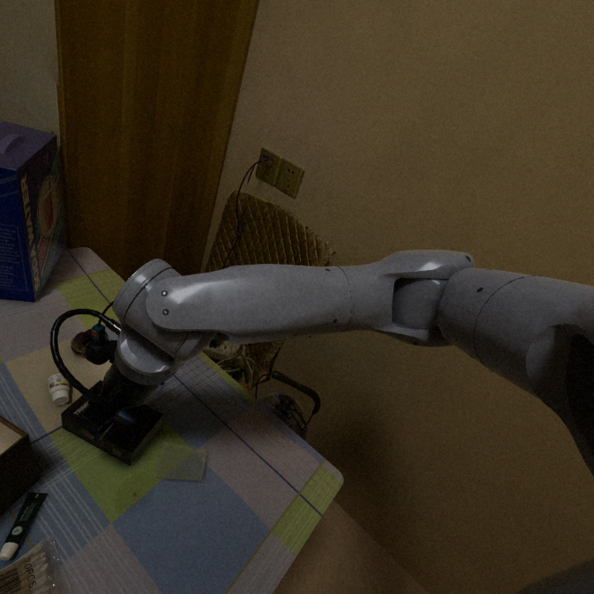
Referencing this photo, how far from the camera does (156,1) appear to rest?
0.71 meters

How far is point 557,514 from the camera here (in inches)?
33.30

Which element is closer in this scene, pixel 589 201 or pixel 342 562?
pixel 589 201

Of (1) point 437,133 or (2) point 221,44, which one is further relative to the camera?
(2) point 221,44

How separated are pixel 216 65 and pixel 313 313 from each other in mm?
881

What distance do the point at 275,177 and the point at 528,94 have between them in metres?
0.63

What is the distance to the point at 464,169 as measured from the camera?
29.68 inches

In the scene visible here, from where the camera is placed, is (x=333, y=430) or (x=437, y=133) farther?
(x=333, y=430)

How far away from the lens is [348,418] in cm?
114.6

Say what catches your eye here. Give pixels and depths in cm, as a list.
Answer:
- translucent plastic cup (186,463): 50.0 cm
- dark green small tube (20,524): 38.5 cm

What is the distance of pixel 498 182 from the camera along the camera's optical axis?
727 millimetres

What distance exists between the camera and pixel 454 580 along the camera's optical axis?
3.569ft

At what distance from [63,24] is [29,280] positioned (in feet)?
1.56

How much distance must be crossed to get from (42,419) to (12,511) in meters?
0.14

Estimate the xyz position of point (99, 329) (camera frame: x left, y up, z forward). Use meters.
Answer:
(0.247, -0.042, 0.397)

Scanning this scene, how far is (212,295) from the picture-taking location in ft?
1.04

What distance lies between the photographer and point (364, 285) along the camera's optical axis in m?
0.38

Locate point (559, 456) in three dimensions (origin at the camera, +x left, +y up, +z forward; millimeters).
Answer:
(-635, -390, 805)
